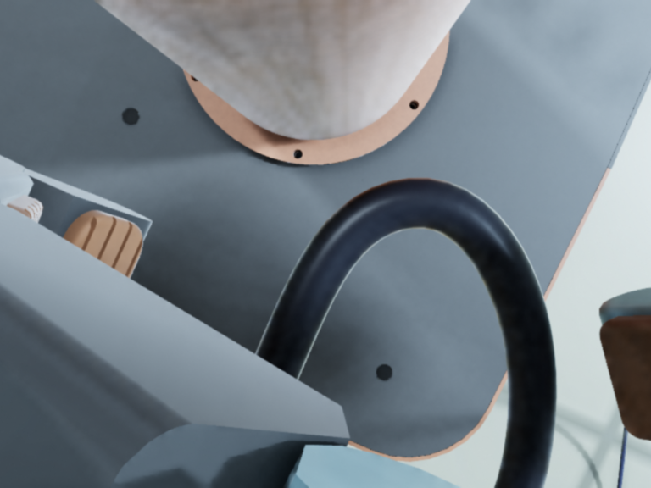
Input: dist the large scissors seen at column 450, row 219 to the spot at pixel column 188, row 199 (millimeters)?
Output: 483 mm
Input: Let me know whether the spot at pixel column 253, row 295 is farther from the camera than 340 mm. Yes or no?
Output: Yes
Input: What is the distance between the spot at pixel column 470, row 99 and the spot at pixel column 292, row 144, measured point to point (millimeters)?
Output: 132 mm
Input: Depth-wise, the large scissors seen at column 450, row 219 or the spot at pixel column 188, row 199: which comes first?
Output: The large scissors seen at column 450, row 219
